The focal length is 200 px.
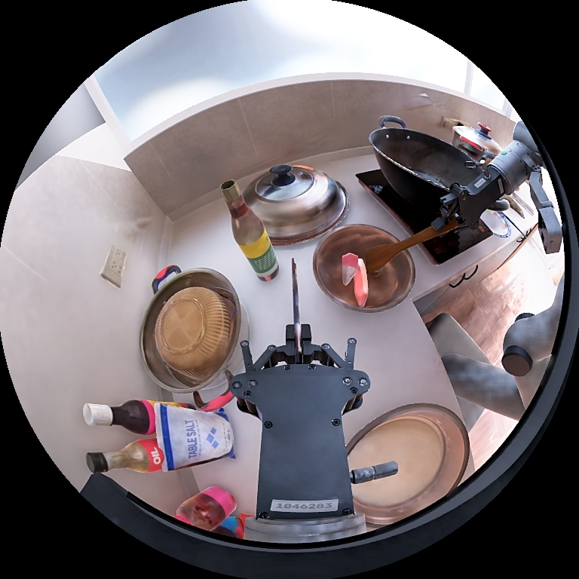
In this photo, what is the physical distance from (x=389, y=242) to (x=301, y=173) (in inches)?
12.43

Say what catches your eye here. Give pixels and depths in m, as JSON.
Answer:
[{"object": "white salt bag", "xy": [179, 426], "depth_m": 0.245}, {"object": "oil bottle", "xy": [141, 457], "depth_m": 0.159}, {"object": "steel pot", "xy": [160, 298], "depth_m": 0.405}, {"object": "domed wok lid", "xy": [278, 189], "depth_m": 0.483}]

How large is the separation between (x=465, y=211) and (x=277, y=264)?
1.236 feet

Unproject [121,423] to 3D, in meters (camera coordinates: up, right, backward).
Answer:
(-0.192, -0.242, -0.170)

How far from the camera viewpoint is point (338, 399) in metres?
0.104

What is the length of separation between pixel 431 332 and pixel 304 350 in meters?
0.918

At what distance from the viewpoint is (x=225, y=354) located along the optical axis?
34.8 centimetres

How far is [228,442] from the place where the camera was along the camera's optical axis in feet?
0.918

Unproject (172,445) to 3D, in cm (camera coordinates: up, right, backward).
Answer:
(-25.1, -18.8, -21.5)

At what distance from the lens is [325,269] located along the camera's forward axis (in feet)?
1.376

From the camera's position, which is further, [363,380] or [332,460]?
[363,380]

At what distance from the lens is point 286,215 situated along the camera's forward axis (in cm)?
46.3

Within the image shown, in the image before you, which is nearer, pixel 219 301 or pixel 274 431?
pixel 274 431

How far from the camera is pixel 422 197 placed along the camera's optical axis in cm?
32.6

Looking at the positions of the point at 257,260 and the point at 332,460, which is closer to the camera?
the point at 332,460

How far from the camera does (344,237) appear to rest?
1.398ft

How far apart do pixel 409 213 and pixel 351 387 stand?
0.466 metres

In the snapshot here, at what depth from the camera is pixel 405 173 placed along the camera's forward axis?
301 millimetres
